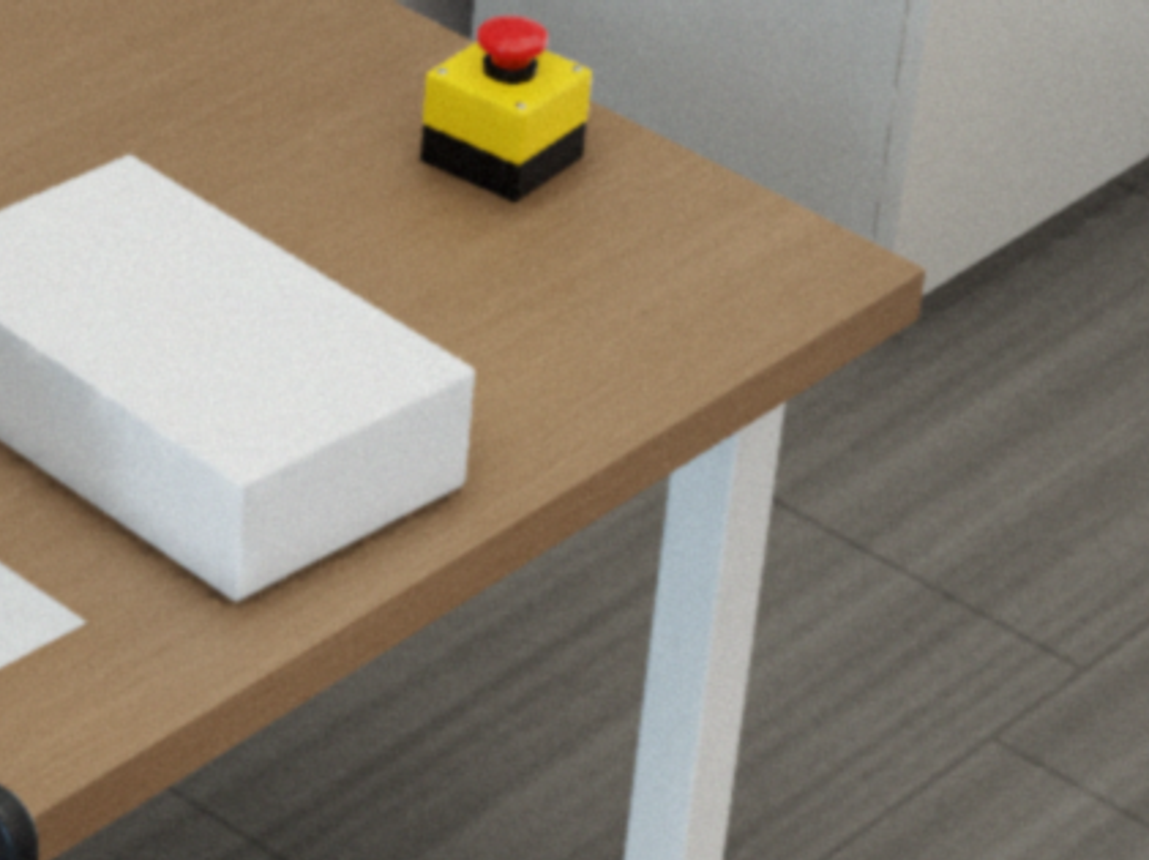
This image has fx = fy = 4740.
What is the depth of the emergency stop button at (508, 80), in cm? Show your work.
Actual size ~ 9.9 cm
Edge pixels: (497, 196), (515, 16)
Size in pixels = sqrt((515 - 497)**2 + (196 - 16)**2) = 181 px
Distance = focal length * actual size / size in pixels = 4740 * 9.9 / 181 = 259.3 cm
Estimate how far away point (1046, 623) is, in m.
3.607
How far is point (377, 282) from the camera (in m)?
2.566
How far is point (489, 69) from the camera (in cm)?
262.7
